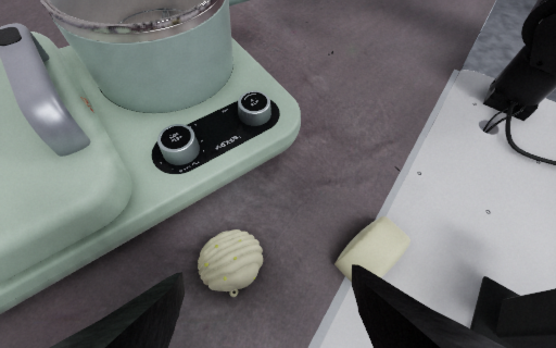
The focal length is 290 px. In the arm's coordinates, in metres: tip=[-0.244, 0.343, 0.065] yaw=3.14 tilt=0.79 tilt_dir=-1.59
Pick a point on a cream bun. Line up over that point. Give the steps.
Cream bun: pixel (232, 262)
Where the gripper would land: (266, 315)
Error right in the picture: about -0.028 m
Error up in the picture: about 0.039 m
Picture right, in the arm's axes = (cos(yaw), sin(yaw)) = (cos(3.14), sin(3.14)) = (-1.000, 0.002)
Picture up, in the arm's axes = (-sin(yaw), cos(yaw)) = (-0.002, -1.000)
Move = error right * picture right + error up * picture up = -0.028 * (-1.000, 0.002) + 0.039 * (-0.002, -1.000) = (0.028, -0.039) m
Target = tip + move = (-0.244, 0.343) + (0.028, -0.039) = (-0.216, 0.304) m
Length of the move = sqrt(0.028^2 + (-0.039)^2) = 0.048 m
Lined up to begin with (within 0.02 m)? 0.048 >= 0.02, so no
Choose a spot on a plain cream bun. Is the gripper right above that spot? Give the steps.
Plain cream bun: pixel (379, 241)
Where the gripper would land: (266, 315)
Error right in the picture: about 0.098 m
Error up in the picture: about 0.051 m
Picture right, in the arm's axes = (cos(yaw), sin(yaw)) = (cos(3.14), sin(3.14)) = (-1.000, 0.002)
Picture up, in the arm's axes = (-sin(yaw), cos(yaw)) = (-0.002, -1.000)
Move = error right * picture right + error up * picture up = 0.098 * (-1.000, 0.002) + 0.051 * (-0.002, -1.000) = (-0.098, -0.051) m
Target = tip + move = (-0.244, 0.343) + (-0.098, -0.051) = (-0.342, 0.292) m
Length of the move = sqrt((-0.098)^2 + (-0.051)^2) = 0.110 m
Lined up (within 0.02 m)? 0.110 >= 0.02, so no
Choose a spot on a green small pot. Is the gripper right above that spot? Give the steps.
Green small pot: pixel (203, 51)
Where the gripper would land: (266, 315)
Error right in the picture: about -0.055 m
Error up in the picture: about 0.209 m
Picture right, in the arm's axes = (cos(yaw), sin(yaw)) = (cos(3.14), sin(3.14)) = (-1.000, 0.002)
Picture up, in the arm's axes = (-sin(yaw), cos(yaw)) = (-0.002, -1.000)
Move = error right * picture right + error up * picture up = -0.055 * (-1.000, 0.002) + 0.209 * (-0.002, -1.000) = (0.055, -0.209) m
Target = tip + move = (-0.244, 0.343) + (0.055, -0.209) = (-0.189, 0.134) m
Length of the move = sqrt(0.055^2 + (-0.209)^2) = 0.216 m
Lined up (within 0.02 m)? 0.216 >= 0.02, so no
